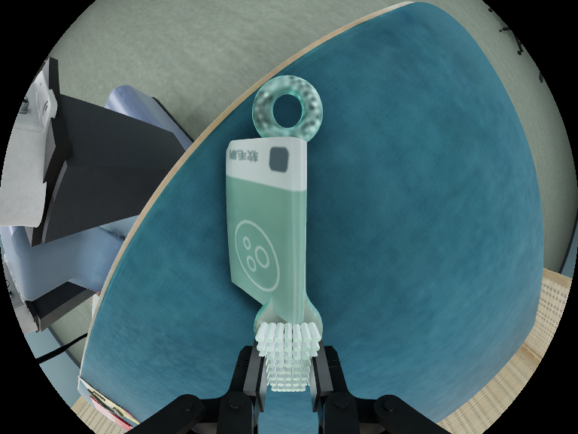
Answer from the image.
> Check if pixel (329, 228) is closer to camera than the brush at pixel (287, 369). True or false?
False
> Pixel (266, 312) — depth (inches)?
Approx. 3.3 in
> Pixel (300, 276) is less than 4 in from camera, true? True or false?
True
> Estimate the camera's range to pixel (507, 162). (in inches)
Approx. 3.9 in
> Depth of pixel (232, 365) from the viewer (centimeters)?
Approx. 12.9 cm
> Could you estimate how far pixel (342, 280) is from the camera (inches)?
Approx. 4.5 in
